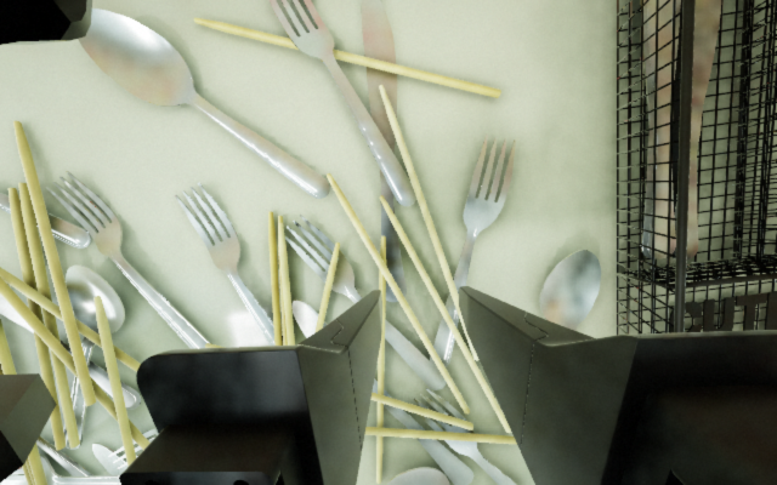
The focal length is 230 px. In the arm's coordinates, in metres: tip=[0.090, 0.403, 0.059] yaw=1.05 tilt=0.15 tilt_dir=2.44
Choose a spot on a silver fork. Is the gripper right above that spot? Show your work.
Silver fork: at (111, 247)
Going straight down, the gripper lands at: (409, 268)
Error right in the picture ≈ -0.214 m
Error up in the picture ≈ 0.029 m
Picture right, in the arm's axes = (cos(yaw), sin(yaw)) = (cos(1.05), sin(1.05)) = (0.498, 0.867)
Picture up, in the arm's axes = (-sin(yaw), cos(yaw)) = (-0.867, 0.498)
Move = error right * picture right + error up * picture up = -0.214 * (0.498, 0.867) + 0.029 * (-0.867, 0.498) = (-0.132, -0.171) m
Target = tip + move = (0.090, 0.403) + (-0.132, -0.171) = (-0.042, 0.232) m
Length of the move = sqrt((-0.132)^2 + (-0.171)^2) = 0.216 m
Lined up (within 0.02 m)? 0.216 >= 0.02, so no
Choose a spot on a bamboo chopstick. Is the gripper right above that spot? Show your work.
Bamboo chopstick: at (111, 367)
Going straight down, the gripper lands at: (409, 268)
Error right in the picture ≈ -0.220 m
Error up in the picture ≈ -0.057 m
Picture right, in the arm's axes = (cos(yaw), sin(yaw)) = (cos(1.05), sin(1.05)) = (0.498, 0.867)
Picture up, in the arm's axes = (-sin(yaw), cos(yaw)) = (-0.867, 0.498)
Move = error right * picture right + error up * picture up = -0.220 * (0.498, 0.867) + (-0.057) * (-0.867, 0.498) = (-0.060, -0.219) m
Target = tip + move = (0.090, 0.403) + (-0.060, -0.219) = (0.030, 0.184) m
Length of the move = sqrt((-0.060)^2 + (-0.219)^2) = 0.227 m
Lined up (within 0.02 m)? 0.227 >= 0.02, so no
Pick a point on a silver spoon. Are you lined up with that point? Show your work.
Silver spoon: at (571, 303)
Going straight down, the gripper lands at: (409, 268)
Error right in the picture ≈ 0.119 m
Error up in the picture ≈ -0.033 m
Picture right, in the arm's axes = (cos(yaw), sin(yaw)) = (cos(1.05), sin(1.05)) = (0.498, 0.867)
Picture up, in the arm's axes = (-sin(yaw), cos(yaw)) = (-0.867, 0.498)
Move = error right * picture right + error up * picture up = 0.119 * (0.498, 0.867) + (-0.033) * (-0.867, 0.498) = (0.088, 0.087) m
Target = tip + move = (0.090, 0.403) + (0.088, 0.087) = (0.178, 0.490) m
Length of the move = sqrt(0.088^2 + 0.087^2) = 0.124 m
Lined up (within 0.02 m)? 0.124 >= 0.02, so no
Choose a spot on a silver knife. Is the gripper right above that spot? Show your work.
Silver knife: at (381, 34)
Going straight down, the gripper lands at: (409, 268)
Error right in the picture ≈ -0.011 m
Error up in the picture ≈ 0.161 m
Picture right, in the arm's axes = (cos(yaw), sin(yaw)) = (cos(1.05), sin(1.05)) = (0.498, 0.867)
Picture up, in the arm's axes = (-sin(yaw), cos(yaw)) = (-0.867, 0.498)
Move = error right * picture right + error up * picture up = -0.011 * (0.498, 0.867) + 0.161 * (-0.867, 0.498) = (-0.145, 0.071) m
Target = tip + move = (0.090, 0.403) + (-0.145, 0.071) = (-0.055, 0.474) m
Length of the move = sqrt((-0.145)^2 + 0.071^2) = 0.161 m
Lined up (within 0.02 m)? 0.161 >= 0.02, so no
